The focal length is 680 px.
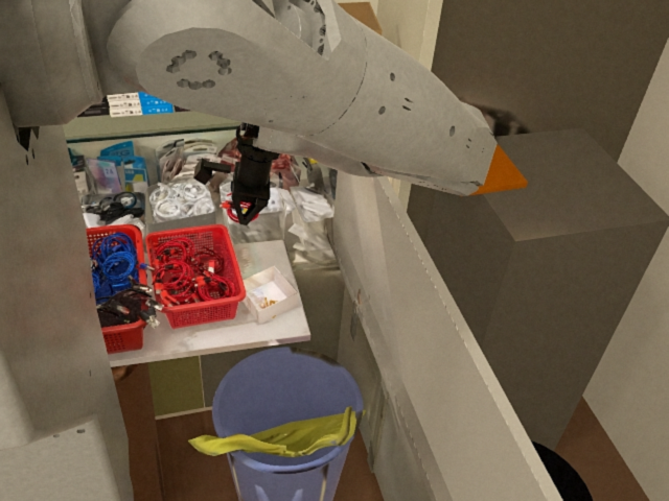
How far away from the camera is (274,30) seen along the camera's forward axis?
473mm

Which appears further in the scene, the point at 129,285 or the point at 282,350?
the point at 282,350

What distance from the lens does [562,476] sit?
132.2 centimetres

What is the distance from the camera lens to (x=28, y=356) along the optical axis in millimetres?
410

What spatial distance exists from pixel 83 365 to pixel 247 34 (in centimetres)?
33.9

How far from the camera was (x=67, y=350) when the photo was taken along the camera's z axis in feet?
1.790

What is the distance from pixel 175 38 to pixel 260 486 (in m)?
1.277

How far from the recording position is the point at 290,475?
1.470 m

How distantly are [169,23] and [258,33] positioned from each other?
60mm

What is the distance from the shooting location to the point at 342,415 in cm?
155.5

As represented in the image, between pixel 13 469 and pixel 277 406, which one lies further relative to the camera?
pixel 277 406

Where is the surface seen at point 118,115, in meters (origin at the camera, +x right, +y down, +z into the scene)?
(-0.437, -0.274, 1.385)

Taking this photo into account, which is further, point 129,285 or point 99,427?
point 129,285

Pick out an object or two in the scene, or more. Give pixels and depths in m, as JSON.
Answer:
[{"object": "red cable coil", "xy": [170, 265], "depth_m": 1.262}, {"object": "blue cable coil", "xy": [105, 272], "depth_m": 1.229}]

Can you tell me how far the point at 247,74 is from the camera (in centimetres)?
49.5

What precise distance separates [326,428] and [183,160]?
2.283 feet

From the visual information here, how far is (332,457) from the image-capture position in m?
1.454

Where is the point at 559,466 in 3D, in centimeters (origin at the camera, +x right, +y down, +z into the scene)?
(44.0, 42.2, 133.8)
